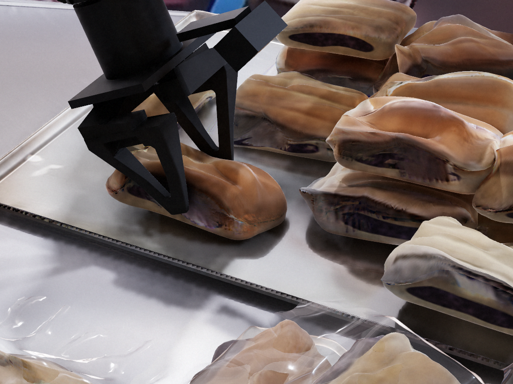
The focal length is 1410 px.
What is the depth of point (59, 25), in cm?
126.3
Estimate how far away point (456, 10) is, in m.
2.521
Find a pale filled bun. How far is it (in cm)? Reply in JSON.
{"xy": [458, 278], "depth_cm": 84.2}
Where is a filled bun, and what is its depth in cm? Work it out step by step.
Position in the image: (393, 151)
Opposite edges: (336, 123), (496, 158)
Size in the image = √((496 - 336)² + (158 - 123)²) = 164 px
Physical size ≈ 11.0 cm
Distance from the camera = focal length × physical size / size in the image = 1410 × 11.0 / 164 = 94.6 cm
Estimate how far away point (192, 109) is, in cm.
102.1
